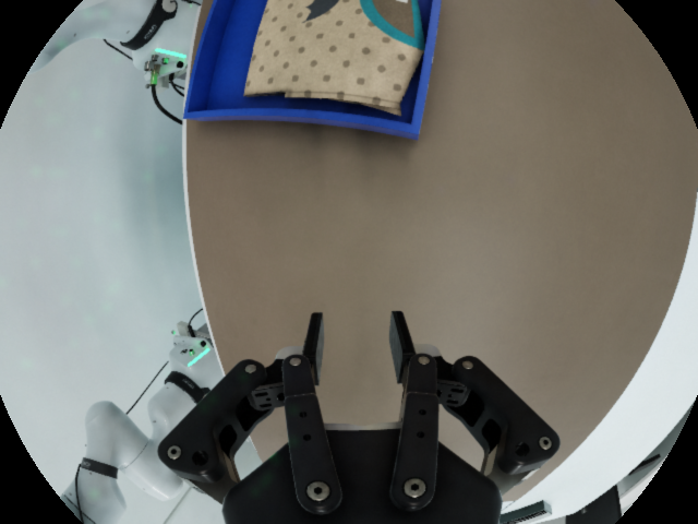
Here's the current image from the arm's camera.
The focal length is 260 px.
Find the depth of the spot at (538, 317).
258 millimeters
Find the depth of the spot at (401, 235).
272 millimeters
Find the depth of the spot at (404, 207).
262 millimeters
